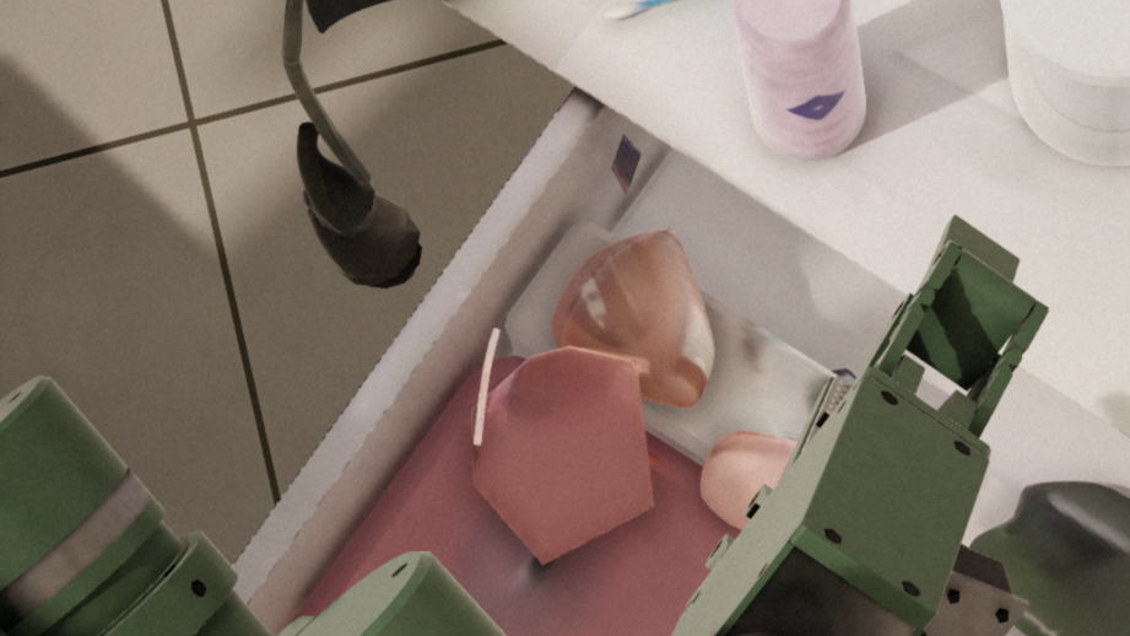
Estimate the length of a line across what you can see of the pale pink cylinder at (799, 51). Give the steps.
Physical span ≈ 3.8 cm
Opposite edges: (741, 61), (858, 42)
Span in the image = √((858 − 741)² + (61 − 42)²) = 119 px
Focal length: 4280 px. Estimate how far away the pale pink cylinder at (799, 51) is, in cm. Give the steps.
Depth = focal length × physical span / span in the image = 4280 × 3.8 / 119 = 136.7 cm
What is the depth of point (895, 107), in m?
1.416
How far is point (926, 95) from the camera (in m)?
1.417
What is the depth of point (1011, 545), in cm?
144.7
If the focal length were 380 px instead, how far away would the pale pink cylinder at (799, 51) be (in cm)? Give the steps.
Depth = focal length × physical span / span in the image = 380 × 3.8 / 119 = 12.1 cm
